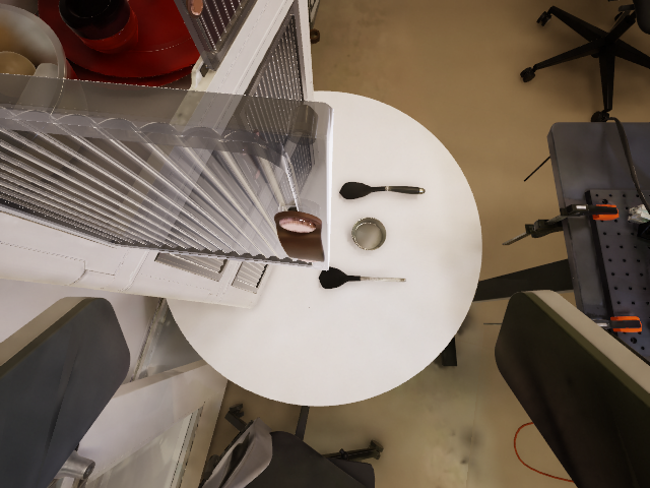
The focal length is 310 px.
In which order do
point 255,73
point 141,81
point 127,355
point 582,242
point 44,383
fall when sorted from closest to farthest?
point 44,383 → point 127,355 → point 141,81 → point 255,73 → point 582,242

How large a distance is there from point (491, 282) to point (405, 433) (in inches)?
33.02

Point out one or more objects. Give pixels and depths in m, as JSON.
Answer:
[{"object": "red container", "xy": [111, 47], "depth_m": 0.338}, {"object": "black spoon", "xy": [354, 188], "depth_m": 0.891}, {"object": "round metal container", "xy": [367, 228], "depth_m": 0.877}]

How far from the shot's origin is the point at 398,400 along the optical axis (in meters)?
1.435

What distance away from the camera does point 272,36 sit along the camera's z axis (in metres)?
0.395

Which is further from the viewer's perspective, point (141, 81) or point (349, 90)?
point (349, 90)

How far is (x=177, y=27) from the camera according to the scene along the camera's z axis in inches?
14.54

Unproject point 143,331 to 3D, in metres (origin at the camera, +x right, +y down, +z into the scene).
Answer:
(-0.551, 0.267, 0.943)

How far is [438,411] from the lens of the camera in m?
1.421

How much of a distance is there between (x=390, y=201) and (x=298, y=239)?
79.0cm

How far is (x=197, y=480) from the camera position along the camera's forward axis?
132.4 cm

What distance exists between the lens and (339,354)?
2.633ft

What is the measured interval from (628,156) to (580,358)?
758 mm

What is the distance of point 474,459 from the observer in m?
1.374

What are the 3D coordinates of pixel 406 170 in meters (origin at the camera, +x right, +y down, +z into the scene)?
(0.242, -0.218, 0.919)

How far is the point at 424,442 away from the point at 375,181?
3.980 ft

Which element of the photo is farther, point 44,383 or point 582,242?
point 582,242

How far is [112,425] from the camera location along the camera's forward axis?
26.14 inches
